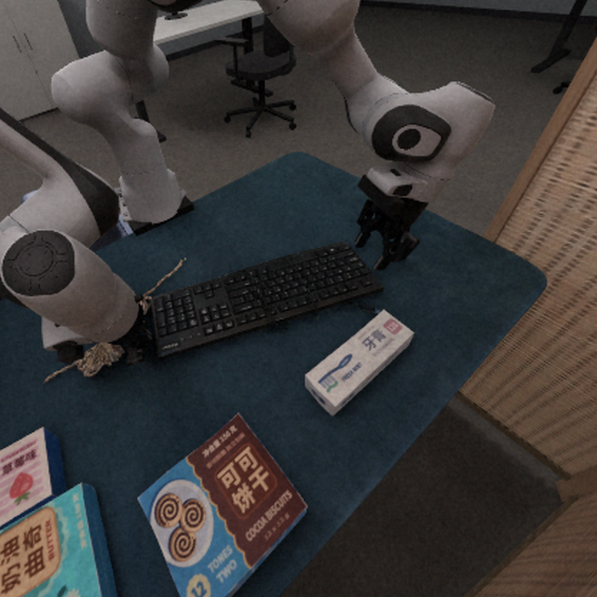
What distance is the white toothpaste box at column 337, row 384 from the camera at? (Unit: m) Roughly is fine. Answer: 0.57
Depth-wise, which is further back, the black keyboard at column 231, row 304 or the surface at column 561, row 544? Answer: surface at column 561, row 544
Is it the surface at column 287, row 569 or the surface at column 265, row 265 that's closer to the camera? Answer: surface at column 287, row 569
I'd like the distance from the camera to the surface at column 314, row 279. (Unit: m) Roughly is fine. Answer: 0.70
